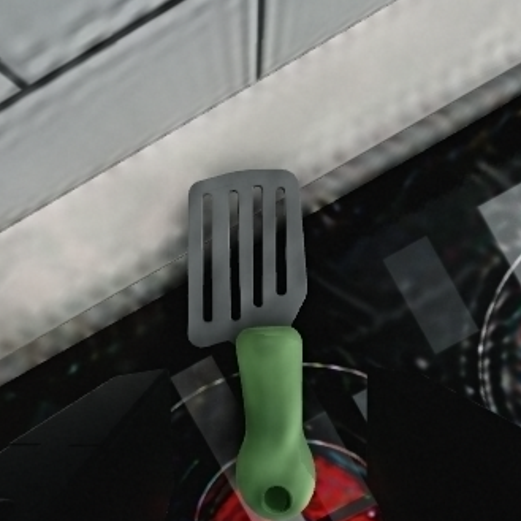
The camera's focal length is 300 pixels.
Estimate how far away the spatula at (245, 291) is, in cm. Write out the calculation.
Physical span ≈ 8.6 cm
Endpoints: (241, 171), (255, 512)
Span in pixels = √((255 − 241)² + (512 − 171)²) = 341 px
Distance from the camera = focal length × physical span ÷ span in pixels = 300 × 8.6 ÷ 341 = 7.6 cm
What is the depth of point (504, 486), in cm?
2.9
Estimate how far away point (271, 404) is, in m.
0.072
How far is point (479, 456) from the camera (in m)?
0.033
